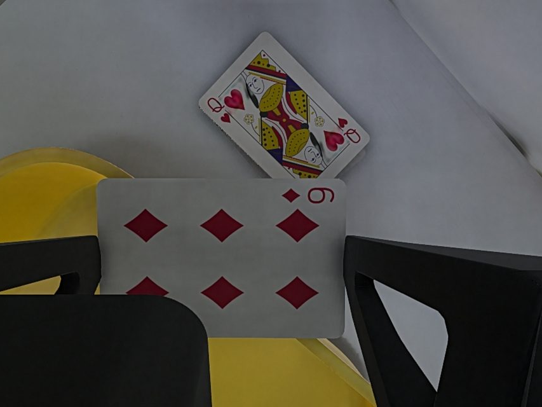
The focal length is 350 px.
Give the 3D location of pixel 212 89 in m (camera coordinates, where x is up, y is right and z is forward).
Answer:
(0.063, -0.032, 0.192)

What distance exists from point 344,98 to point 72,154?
0.142 m

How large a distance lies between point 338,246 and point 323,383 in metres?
0.124

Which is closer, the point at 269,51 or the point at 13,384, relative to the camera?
the point at 13,384

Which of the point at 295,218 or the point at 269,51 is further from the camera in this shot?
the point at 269,51

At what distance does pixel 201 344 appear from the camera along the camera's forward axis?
0.036 meters

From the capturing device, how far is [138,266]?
11.8 centimetres

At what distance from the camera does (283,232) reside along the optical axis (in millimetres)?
118

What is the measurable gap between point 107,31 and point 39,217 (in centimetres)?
10.9

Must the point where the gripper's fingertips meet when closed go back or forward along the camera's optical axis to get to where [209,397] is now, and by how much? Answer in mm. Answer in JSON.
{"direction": "back", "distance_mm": 78}

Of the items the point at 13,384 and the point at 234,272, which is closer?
the point at 13,384

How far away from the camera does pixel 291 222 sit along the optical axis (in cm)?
11.8

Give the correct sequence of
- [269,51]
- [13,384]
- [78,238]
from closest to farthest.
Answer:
1. [13,384]
2. [78,238]
3. [269,51]

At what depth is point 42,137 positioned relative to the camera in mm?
197

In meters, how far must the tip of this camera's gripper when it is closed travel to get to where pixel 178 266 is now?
0.016

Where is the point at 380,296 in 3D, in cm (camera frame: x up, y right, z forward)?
(-5.4, 6.4, 20.6)

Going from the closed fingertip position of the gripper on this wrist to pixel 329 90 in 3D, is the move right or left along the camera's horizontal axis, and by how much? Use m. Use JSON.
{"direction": "right", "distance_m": 0.049}

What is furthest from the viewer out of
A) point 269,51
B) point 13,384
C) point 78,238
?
point 269,51

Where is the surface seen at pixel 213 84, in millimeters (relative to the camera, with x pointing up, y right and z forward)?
(65, -31, 192)

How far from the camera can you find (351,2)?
198mm

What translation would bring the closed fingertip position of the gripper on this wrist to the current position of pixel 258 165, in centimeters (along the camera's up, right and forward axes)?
(3.8, 1.0, 7.9)

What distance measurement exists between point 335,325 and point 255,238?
40mm

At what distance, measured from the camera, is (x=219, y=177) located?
0.658ft

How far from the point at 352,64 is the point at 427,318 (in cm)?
15.3

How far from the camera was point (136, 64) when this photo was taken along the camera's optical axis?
0.196 metres

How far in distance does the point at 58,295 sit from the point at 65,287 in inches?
3.07

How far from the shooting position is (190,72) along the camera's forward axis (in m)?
0.197
